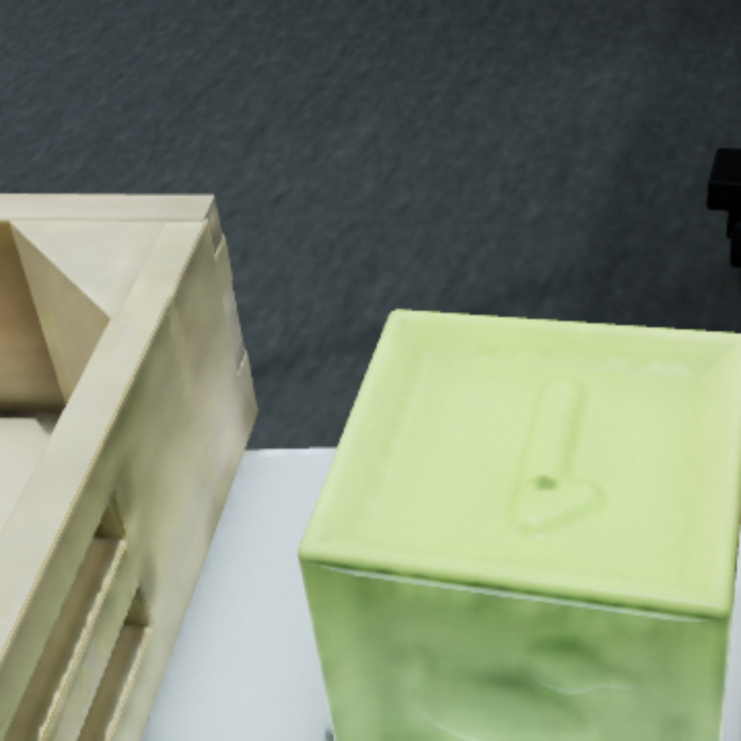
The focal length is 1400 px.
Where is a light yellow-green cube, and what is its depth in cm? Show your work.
Location: (540, 577)
Edge pixels: (309, 520), (738, 550)
Apparent size = √((738 - 309)² + (550 - 520)²) = 430 px
Real size ≈ 5.4 cm
Distance = focal length · real size / apparent size = 1400 · 5.4 / 430 = 17.6 cm
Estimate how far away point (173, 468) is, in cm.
23.7
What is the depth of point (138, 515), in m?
0.221
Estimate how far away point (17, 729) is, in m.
0.192
